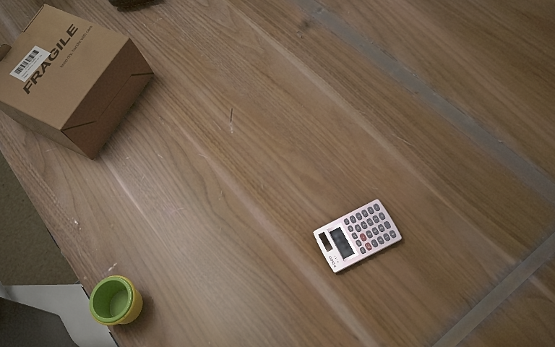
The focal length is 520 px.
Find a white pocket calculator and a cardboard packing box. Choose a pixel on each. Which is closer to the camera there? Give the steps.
White pocket calculator: pixel (354, 241), depth ≈ 59.0 cm
Cardboard packing box: pixel (103, 73), depth ≈ 66.1 cm
Depths: 59.0 < 66.1
Closer: white pocket calculator
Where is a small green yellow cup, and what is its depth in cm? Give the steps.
Location: (103, 302)
Edge pixels: (111, 277), (111, 322)
Apparent size = 322 − 277 = 45 px
Physical size ≈ 5.0 cm
Depth = focal length × physical size ÷ apparent size = 520 × 5.0 ÷ 45 = 57.8 cm
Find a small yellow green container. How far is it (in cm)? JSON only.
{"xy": [136, 299], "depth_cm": 59.6}
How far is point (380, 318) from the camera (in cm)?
55.8
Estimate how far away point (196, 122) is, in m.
0.71
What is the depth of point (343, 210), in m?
0.62
